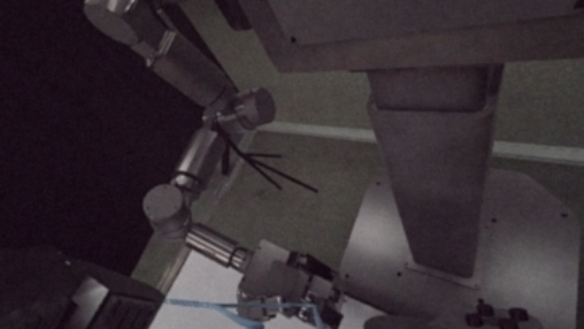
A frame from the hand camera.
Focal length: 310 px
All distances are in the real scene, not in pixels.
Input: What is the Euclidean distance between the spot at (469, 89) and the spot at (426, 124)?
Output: about 0.066 meters
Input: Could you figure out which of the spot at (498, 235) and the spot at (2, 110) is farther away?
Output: the spot at (2, 110)
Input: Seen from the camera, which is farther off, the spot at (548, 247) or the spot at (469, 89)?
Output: the spot at (548, 247)
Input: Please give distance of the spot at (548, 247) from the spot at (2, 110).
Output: about 1.945 meters
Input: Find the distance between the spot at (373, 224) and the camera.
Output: about 1.006 meters
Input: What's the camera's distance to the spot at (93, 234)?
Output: about 1.580 meters
